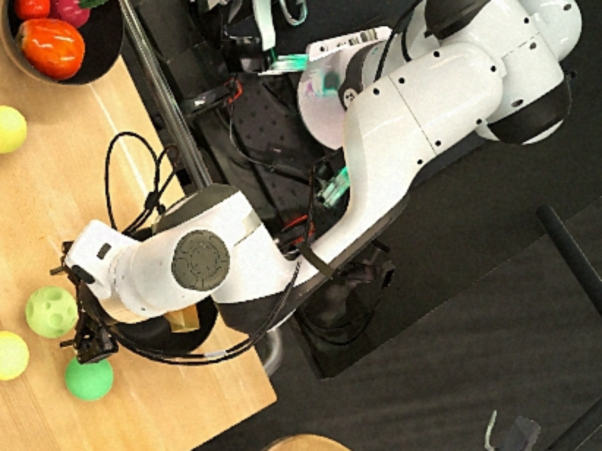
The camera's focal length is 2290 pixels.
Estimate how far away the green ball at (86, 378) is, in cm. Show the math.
Actual span ≈ 6.0 cm
Edges: (64, 378), (112, 380)
Span in the image = sqrt((112 - 64)^2 + (380 - 378)^2) = 48 px
Depth = focal length * actual span / span in the image = 2290 * 6.0 / 48 = 286.2 cm
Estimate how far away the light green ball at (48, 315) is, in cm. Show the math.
Actual span ≈ 6.5 cm
Edges: (39, 335), (63, 288)
Span in the image = sqrt((63 - 39)^2 + (335 - 288)^2) = 53 px
Depth = focal length * actual span / span in the image = 2290 * 6.5 / 53 = 280.8 cm
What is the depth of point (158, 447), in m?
2.950
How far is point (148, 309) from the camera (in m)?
2.634
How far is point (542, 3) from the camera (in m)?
2.718
